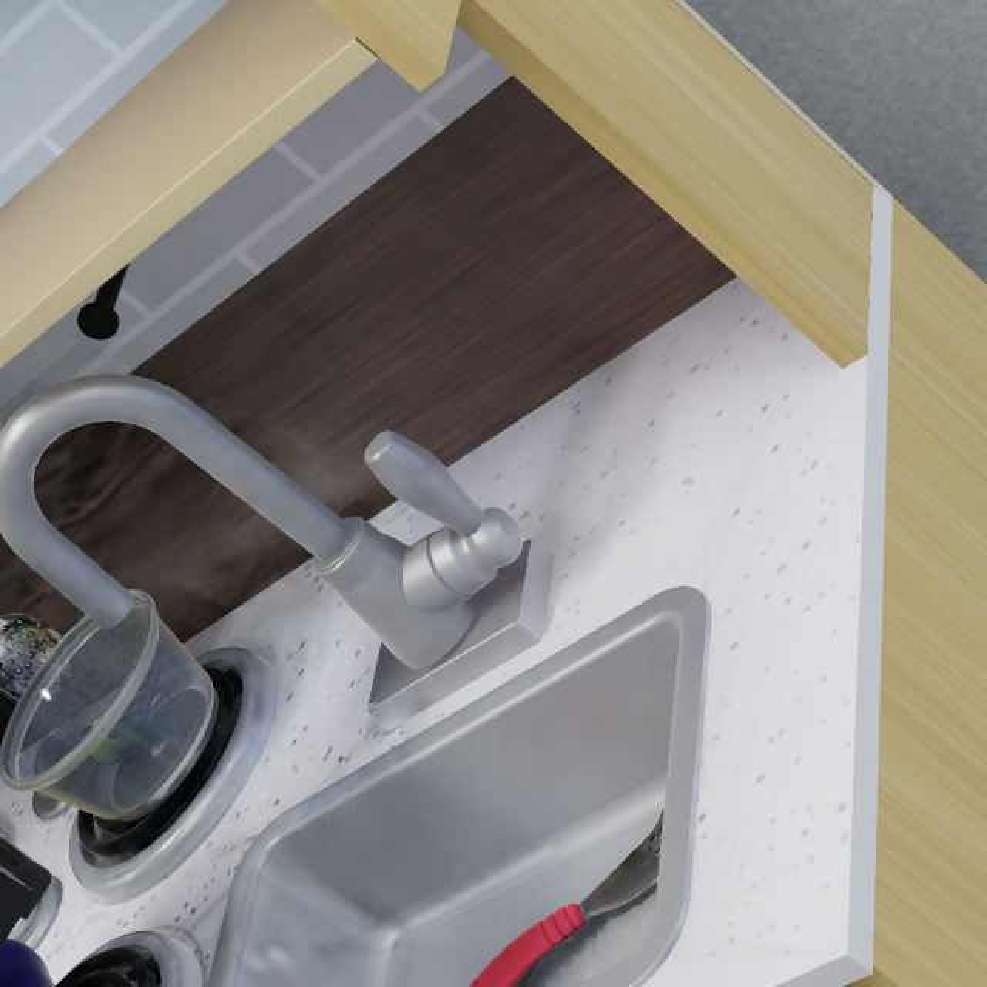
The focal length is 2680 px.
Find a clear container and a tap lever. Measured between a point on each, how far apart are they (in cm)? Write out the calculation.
Clear container: at (159, 683), depth: about 118.0 cm
Tap lever: at (395, 460), depth: about 103.5 cm
Gap in the image plane: about 13.4 cm
Depth gap = 118.0 - 103.5 = 14.5 cm
Distance = sqrt(gap in the image plane^2 + depth gap^2) = sqrt(13.4^2 + 14.5^2) = 19.7 cm
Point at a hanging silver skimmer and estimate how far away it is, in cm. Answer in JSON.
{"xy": [48, 640], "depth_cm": 127.4}
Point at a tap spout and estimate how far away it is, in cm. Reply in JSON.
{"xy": [36, 551], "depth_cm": 107.4}
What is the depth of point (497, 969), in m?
1.041
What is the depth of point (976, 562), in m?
0.979
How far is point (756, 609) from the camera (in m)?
0.955
